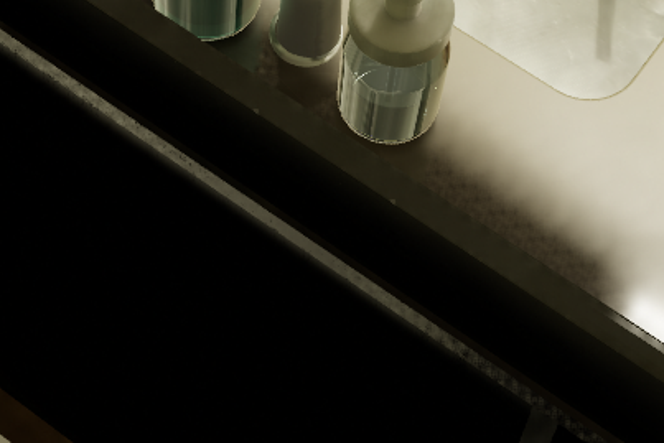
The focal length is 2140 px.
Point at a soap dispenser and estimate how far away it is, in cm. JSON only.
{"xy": [409, 96], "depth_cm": 121.4}
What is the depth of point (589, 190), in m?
1.258
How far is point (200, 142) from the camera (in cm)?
125.2
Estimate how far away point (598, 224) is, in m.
1.247
